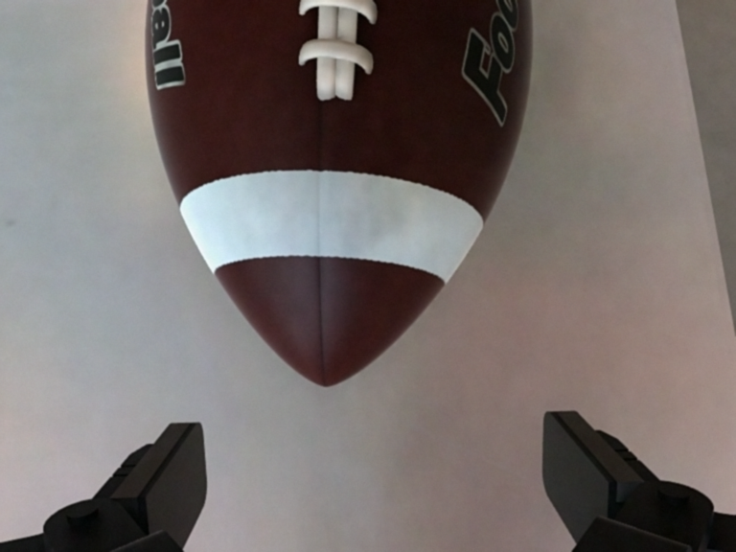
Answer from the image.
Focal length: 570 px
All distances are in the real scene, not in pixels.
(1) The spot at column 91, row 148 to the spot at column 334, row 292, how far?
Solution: Close to 7.6 inches.
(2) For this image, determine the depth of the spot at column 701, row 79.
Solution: It's roughly 45.6 inches from the lens.
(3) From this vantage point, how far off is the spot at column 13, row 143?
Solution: I'd estimate 11.6 inches.
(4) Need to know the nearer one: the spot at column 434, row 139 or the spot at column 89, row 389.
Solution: the spot at column 434, row 139
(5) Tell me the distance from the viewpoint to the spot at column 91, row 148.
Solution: Roughly 11.6 inches.
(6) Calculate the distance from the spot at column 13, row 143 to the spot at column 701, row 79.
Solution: I get 50.0 inches.
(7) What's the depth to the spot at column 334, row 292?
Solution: The camera is 6.9 inches from the spot at column 334, row 292.
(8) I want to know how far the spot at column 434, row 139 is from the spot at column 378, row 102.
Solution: My estimate is 0.8 inches.
